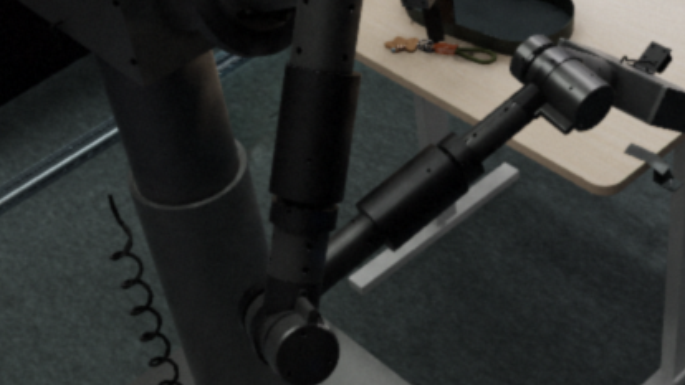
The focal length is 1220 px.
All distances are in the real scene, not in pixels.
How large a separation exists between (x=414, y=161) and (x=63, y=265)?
68.29 inches

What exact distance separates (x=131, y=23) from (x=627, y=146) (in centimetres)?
74.7

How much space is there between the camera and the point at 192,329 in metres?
1.693

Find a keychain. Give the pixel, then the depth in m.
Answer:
[412, 47], 1.892 m

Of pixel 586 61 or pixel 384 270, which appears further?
pixel 384 270

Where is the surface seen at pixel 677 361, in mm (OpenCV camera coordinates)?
(613, 309, 2226)

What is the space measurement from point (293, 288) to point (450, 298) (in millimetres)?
1480

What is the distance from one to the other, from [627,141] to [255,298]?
0.728 metres

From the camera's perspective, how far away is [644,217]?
102.82 inches

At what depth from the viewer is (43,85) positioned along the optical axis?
3259 mm

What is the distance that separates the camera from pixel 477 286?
2.529m

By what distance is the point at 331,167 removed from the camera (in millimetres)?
1041

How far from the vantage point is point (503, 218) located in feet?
8.740

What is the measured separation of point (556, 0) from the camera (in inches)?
75.74

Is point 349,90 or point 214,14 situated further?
point 214,14

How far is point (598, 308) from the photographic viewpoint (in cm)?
244.3

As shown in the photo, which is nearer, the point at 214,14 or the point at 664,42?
the point at 214,14

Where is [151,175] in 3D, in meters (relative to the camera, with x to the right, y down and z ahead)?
(-0.236, -0.021, 1.515)
